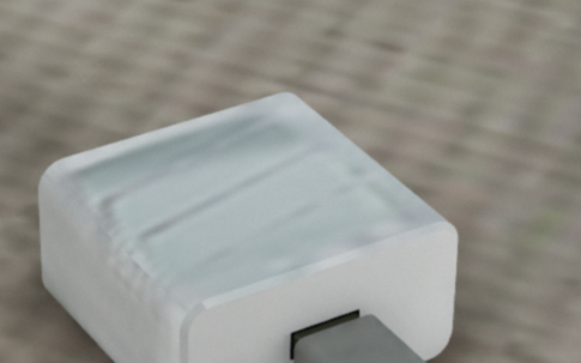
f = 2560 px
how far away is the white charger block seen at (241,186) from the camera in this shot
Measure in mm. Approximately 418 millimeters.
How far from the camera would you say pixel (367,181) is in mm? Approximately 420 millimeters.
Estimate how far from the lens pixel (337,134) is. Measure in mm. Approximately 433 millimeters.
